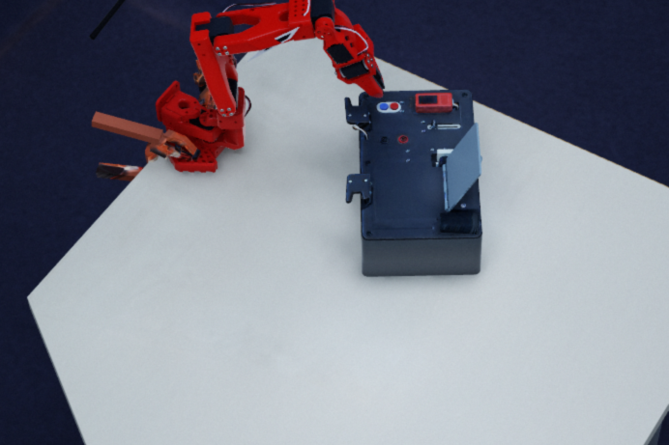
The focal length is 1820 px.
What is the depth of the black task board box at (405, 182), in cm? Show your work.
Physical span ≈ 17.6 cm
Opposite edges: (346, 183), (478, 182)
Span in the image = √((478 - 346)² + (183 - 182)²) = 132 px
Distance from the camera = focal length × physical span / span in the image = 1820 × 17.6 / 132 = 242.7 cm
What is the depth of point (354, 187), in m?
2.342
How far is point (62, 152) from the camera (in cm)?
349.9
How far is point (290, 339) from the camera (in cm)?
232.5
